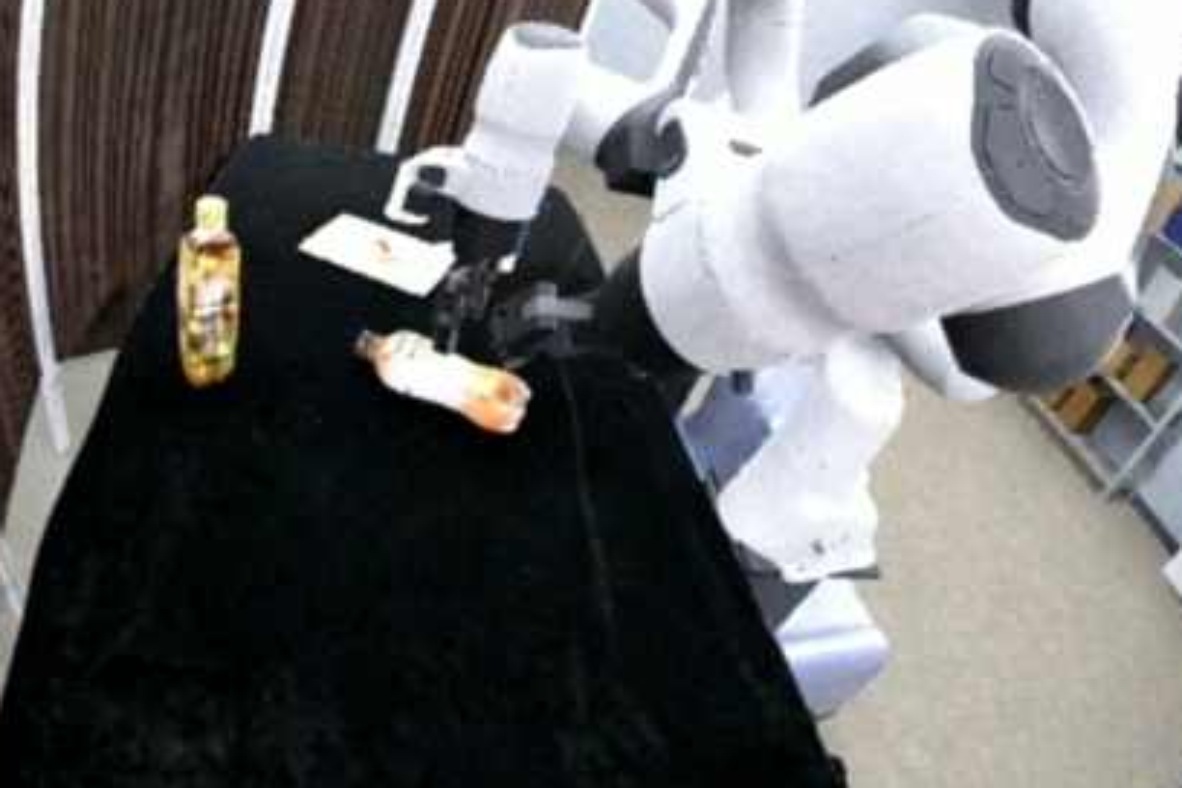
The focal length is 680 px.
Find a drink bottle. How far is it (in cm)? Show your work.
Pixel: (499, 404)
Opposite edges: (371, 347), (524, 411)
Span in pixels = √((524 - 371)² + (411 - 347)²) = 166 px
Real span ≈ 19.3 cm
Depth = focal length × real span / span in pixels = 680 × 19.3 / 166 = 79.1 cm
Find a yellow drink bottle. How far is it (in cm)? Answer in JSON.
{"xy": [201, 253], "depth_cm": 56.1}
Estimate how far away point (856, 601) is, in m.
1.30
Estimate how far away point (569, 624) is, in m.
0.60
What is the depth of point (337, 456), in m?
0.66
